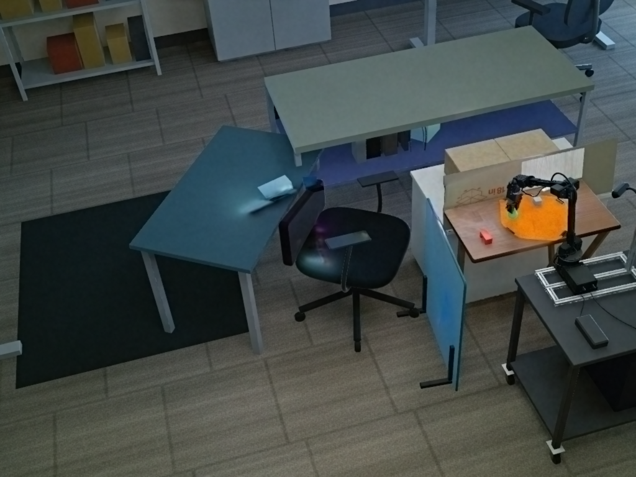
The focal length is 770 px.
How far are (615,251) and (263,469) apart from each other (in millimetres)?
2201

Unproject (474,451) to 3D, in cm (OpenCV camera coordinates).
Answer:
(66.6, 90.3, 328.5)

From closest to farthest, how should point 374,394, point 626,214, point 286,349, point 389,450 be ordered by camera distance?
point 389,450 → point 374,394 → point 286,349 → point 626,214

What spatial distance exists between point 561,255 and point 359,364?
3.701 ft

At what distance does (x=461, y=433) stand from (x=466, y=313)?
703 mm

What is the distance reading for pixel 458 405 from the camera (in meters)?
3.462

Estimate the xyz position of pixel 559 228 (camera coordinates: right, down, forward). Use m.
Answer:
(1.015, -0.041, 3.256)

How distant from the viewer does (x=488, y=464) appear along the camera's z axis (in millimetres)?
3232

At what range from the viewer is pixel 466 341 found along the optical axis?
3.736 metres

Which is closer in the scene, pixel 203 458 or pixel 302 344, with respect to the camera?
pixel 203 458

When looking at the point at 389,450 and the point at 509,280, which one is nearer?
the point at 389,450

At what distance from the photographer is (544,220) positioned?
3300 millimetres

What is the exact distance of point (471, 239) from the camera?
324.7cm

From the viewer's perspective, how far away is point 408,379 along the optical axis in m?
3.588

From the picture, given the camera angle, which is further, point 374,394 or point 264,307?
point 264,307

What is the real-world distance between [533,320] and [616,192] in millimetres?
1074

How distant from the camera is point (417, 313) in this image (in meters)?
3.837

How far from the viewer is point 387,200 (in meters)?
4.576

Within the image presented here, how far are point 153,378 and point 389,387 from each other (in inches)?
44.19

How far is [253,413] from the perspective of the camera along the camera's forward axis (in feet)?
11.502

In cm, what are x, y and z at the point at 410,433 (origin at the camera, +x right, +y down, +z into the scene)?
(40.2, 84.8, 337.2)

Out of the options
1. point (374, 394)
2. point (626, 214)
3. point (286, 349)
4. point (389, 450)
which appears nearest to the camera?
point (389, 450)

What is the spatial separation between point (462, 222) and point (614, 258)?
63.2cm
